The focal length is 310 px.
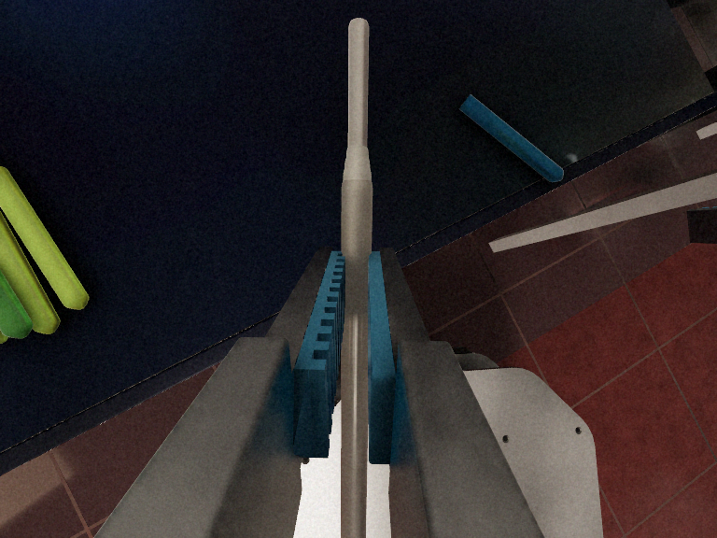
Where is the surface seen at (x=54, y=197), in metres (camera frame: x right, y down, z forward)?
(-0.188, -0.044, 0.192)

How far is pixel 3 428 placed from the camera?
0.583 feet

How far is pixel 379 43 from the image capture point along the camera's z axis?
23.4 cm

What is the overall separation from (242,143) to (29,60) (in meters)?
0.138

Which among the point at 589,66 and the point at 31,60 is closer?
the point at 31,60

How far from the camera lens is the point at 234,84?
21.5 centimetres

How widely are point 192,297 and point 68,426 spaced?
99 millimetres

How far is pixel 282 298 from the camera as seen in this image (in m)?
0.207

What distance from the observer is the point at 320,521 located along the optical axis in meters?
0.473

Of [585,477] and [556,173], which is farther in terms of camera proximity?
[585,477]

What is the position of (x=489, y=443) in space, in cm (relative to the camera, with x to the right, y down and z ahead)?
(1.0, 1.3, 2.4)

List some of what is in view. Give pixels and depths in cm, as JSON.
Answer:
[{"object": "blue grip", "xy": [476, 106], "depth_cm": 22.8}, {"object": "yellow swatter", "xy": [11, 191], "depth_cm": 18.0}, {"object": "white rod", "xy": [354, 352], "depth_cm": 8.2}]

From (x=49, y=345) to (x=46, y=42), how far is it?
192 millimetres

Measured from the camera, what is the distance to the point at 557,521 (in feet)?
1.734

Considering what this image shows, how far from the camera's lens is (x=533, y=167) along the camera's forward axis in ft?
0.781

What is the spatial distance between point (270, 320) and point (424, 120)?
0.184 metres

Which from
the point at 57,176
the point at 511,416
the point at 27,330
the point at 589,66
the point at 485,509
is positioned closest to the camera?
the point at 485,509

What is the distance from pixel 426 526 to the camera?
1.9 cm
